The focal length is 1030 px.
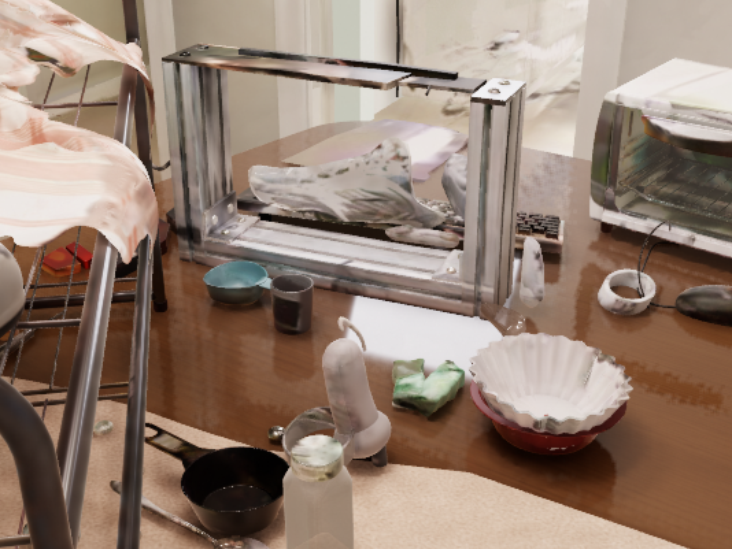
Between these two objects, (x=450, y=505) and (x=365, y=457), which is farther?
(x=365, y=457)

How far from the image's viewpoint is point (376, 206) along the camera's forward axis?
1340 millimetres

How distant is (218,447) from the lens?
38.66 inches

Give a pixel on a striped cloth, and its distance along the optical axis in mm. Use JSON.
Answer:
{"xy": [54, 174], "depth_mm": 685}

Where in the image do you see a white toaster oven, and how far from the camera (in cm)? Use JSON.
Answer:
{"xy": [724, 167], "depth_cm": 127.5}

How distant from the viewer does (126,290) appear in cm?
122.0

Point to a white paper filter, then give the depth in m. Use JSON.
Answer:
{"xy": [513, 367], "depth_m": 1.037}

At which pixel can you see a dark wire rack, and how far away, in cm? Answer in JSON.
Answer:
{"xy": [48, 538], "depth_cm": 37.6}

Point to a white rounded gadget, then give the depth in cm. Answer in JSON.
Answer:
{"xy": [347, 363], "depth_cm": 91.1}

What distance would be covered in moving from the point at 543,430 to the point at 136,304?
0.38 meters

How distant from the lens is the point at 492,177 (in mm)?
1134

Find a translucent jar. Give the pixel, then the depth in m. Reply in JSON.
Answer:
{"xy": [307, 505], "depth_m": 0.793}

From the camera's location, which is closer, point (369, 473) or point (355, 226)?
point (369, 473)

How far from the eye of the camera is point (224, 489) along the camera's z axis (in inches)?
36.16

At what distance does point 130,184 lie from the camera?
2.259ft

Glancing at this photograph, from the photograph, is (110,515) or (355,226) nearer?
(110,515)

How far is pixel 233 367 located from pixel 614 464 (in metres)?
0.42

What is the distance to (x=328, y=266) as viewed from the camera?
1.27 m

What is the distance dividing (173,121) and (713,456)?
736mm

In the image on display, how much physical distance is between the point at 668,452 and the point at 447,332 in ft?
1.00

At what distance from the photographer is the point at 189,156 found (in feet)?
4.21

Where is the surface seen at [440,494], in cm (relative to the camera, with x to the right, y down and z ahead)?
(6.6, 19.7, 91.4)

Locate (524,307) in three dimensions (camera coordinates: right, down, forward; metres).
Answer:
(0.192, 0.040, 1.244)
